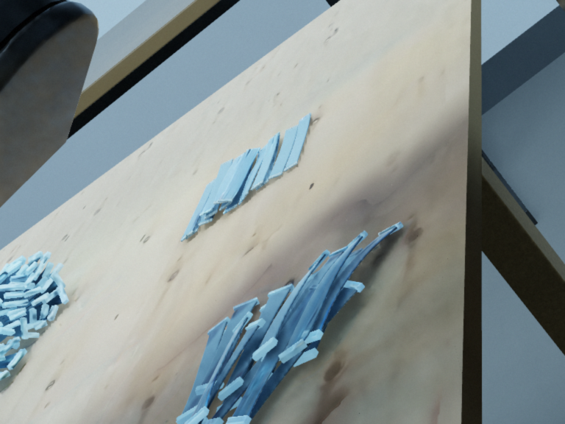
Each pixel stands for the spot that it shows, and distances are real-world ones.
(1) Any idea how far point column 552, row 412 is from point column 124, row 59?
Solution: About 3.1 feet apart.
(2) Any idea how far point column 488, row 283 is from point column 238, row 353?
Solution: About 6.0 feet apart.
(3) Any idea how far point column 512, row 285 is from point column 8, row 308?
Solution: About 1.6 feet apart.
